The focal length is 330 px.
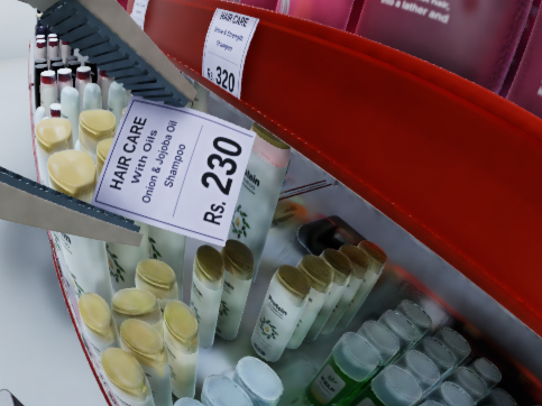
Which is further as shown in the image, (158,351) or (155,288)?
(155,288)

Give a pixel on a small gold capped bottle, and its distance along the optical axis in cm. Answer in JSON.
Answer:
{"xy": [291, 313], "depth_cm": 29.1}

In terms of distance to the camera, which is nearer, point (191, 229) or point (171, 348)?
point (191, 229)

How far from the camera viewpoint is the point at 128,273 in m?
0.284

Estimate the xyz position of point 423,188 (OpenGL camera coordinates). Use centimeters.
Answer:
(4.7, 0.4, -9.3)

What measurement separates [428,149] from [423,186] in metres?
0.012

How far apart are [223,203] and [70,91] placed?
1.658ft

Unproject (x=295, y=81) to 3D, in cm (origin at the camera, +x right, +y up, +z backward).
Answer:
(1.0, 4.8, -12.3)

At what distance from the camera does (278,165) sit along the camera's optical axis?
0.332m

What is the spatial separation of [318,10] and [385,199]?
0.258 ft

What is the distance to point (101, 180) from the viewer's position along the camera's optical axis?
98mm

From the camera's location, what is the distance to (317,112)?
0.118 m

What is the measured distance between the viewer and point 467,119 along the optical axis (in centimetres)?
7.7

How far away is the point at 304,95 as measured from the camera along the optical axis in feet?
0.397

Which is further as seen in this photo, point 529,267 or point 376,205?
point 376,205

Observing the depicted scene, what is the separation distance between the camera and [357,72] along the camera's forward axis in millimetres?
101

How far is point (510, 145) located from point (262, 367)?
8.65 inches

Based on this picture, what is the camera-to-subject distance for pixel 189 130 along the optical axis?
0.104 m

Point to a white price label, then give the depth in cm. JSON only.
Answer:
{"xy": [174, 169], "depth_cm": 10.1}
